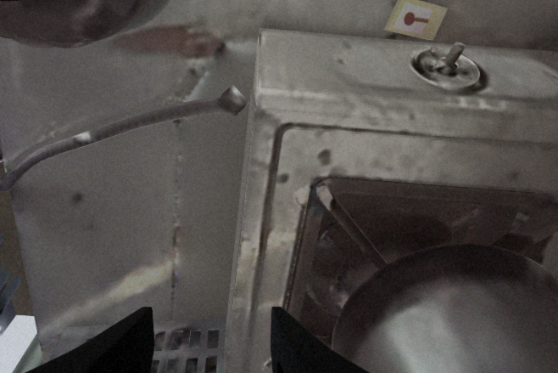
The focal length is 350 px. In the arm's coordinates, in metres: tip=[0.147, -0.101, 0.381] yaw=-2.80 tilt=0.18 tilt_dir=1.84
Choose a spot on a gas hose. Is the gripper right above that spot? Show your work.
Gas hose: pixel (158, 115)
Where the gripper would land: (230, 96)
Error right in the picture ≈ -0.056 m
Error up in the picture ≈ 0.008 m (measured parallel to the ground, though from here the point appears below the landing spot)
Picture right, in the arm's axes = (cos(yaw), sin(yaw)) = (cos(-2.80), sin(-2.80)) = (-0.942, -0.335)
Picture up, in the arm's axes = (-sin(yaw), cos(yaw)) = (0.335, -0.942)
Move = error right · picture right + error up · picture up = -0.056 · (-0.942, -0.335) + 0.008 · (0.335, -0.942) = (0.055, 0.011) m
New position = tip + move = (0.147, -0.101) + (0.055, 0.011) = (0.202, -0.090) m
Length of the move = √(0.055² + 0.011²) = 0.056 m
Lined up (within 0.02 m)? 0.056 ≥ 0.02, so no
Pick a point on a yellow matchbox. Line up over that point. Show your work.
Yellow matchbox: pixel (415, 17)
Where the gripper would land: (230, 96)
Error right in the picture ≈ 0.178 m
Error up in the picture ≈ 0.080 m
Picture right, in the arm's axes = (cos(yaw), sin(yaw)) = (cos(-2.80), sin(-2.80)) = (-0.942, -0.335)
Picture up, in the arm's axes = (-sin(yaw), cos(yaw)) = (0.335, -0.942)
Move = error right · picture right + error up · picture up = 0.178 · (-0.942, -0.335) + 0.080 · (0.335, -0.942) = (-0.141, -0.135) m
New position = tip + move = (0.147, -0.101) + (-0.141, -0.135) = (0.006, -0.236) m
Length of the move = √((-0.141)² + (-0.135)²) = 0.195 m
Lined up to begin with (within 0.02 m)? 0.195 ≥ 0.02, so no
